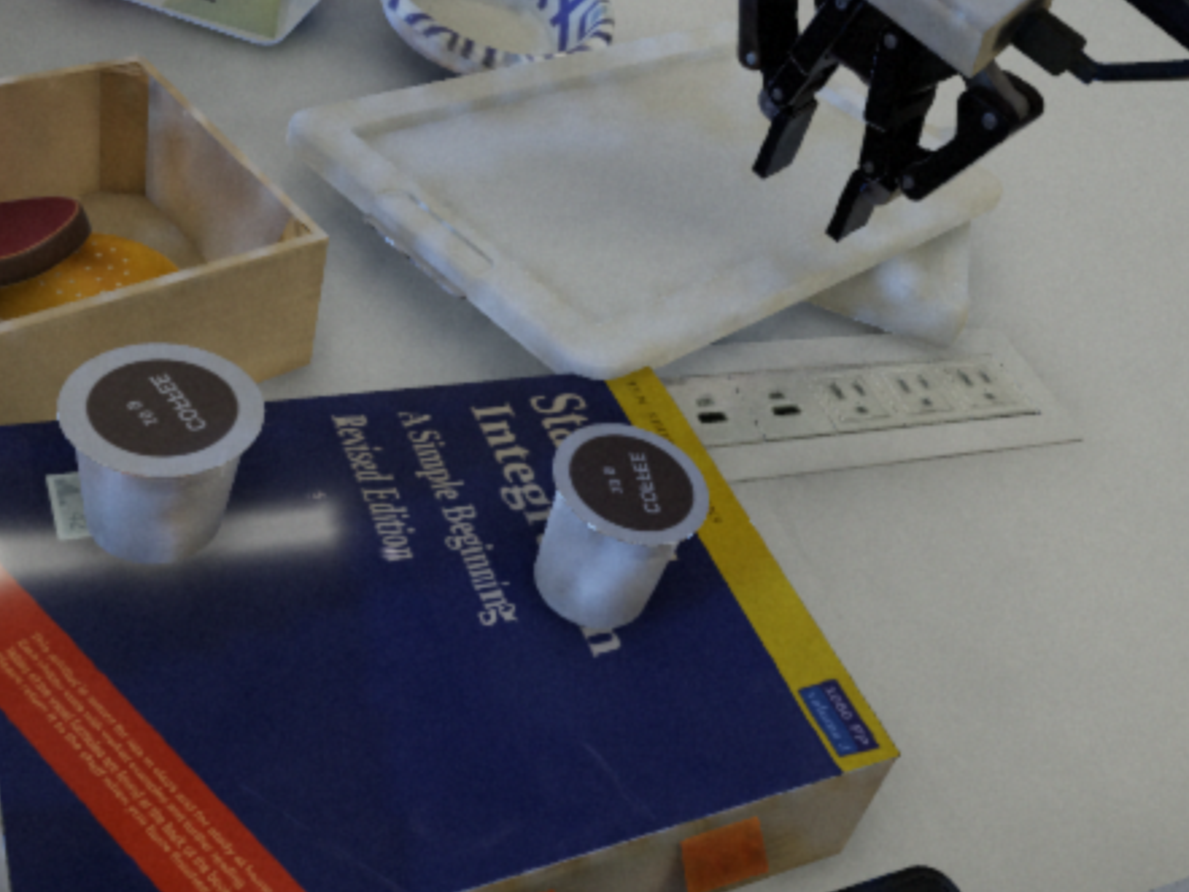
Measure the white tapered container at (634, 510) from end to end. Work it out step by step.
Real size ≈ 6.1 cm
Edge pixels: (605, 627), (640, 428)
Apparent size = √((640 − 605)² + (627 − 428)²) = 202 px
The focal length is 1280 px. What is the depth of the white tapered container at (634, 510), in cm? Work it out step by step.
Distance = focal length × real size ÷ apparent size = 1280 × 6.1 ÷ 202 = 38.7 cm
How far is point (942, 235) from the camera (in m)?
0.669
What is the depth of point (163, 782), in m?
0.317
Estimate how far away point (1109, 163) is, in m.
0.861
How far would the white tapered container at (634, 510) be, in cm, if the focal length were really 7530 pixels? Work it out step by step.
Distance = focal length × real size ÷ apparent size = 7530 × 6.1 ÷ 202 = 227.4 cm
